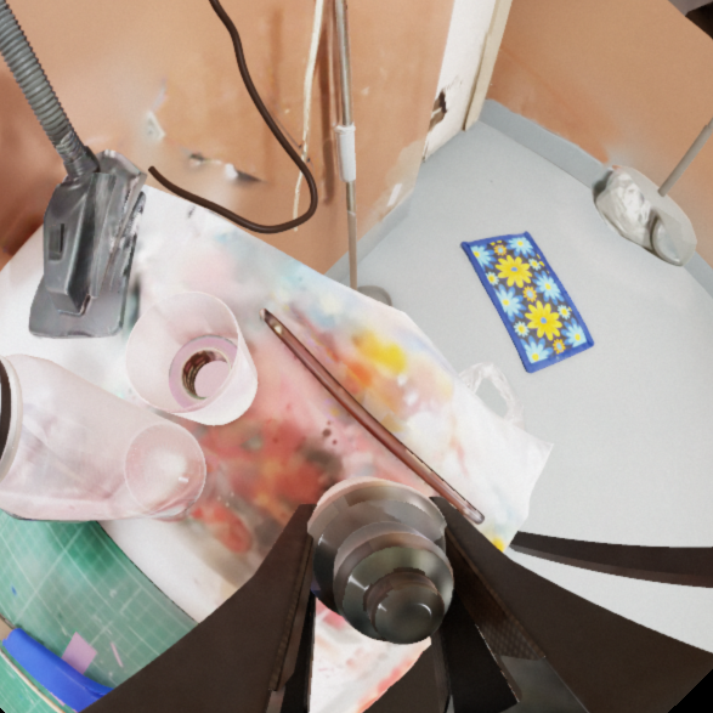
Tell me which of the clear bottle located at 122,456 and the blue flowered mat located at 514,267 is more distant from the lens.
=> The blue flowered mat.
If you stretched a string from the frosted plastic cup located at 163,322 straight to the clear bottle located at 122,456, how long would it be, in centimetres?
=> ~7.9 cm.
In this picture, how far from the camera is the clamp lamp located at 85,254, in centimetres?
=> ~17.1 cm.
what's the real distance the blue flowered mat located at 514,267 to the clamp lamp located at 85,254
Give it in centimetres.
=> ~120.4 cm.
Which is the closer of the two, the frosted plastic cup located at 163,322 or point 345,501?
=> Point 345,501.
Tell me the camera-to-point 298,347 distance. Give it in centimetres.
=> ~18.6 cm.
